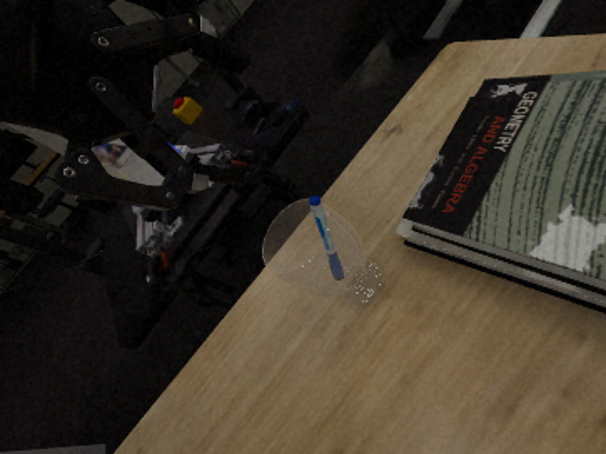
Along the camera's viewing axis, the glass cup located at (334,256) is 23.8 cm out.
Of pixel (488,65) and pixel (194,30), the one with the larger depth is pixel (488,65).
Taking depth into account, the glass cup located at (334,256) and the blue marker located at (323,224) are 3.2 cm apart.
Along the camera's viewing axis, pixel (431,453) is 22.2 cm out.
Straight-line distance, pixel (194,30) to pixel (501,353): 34.6 cm.
The additional distance from the camera to pixel (137,286), beyond the blue marker located at (323,224), is 38.8 cm.
The camera's distance to pixel (321,299) is greater than its distance to pixel (501,353) by 14.9 cm.
The camera's distance to pixel (506,301) comes out to 23.7 cm.
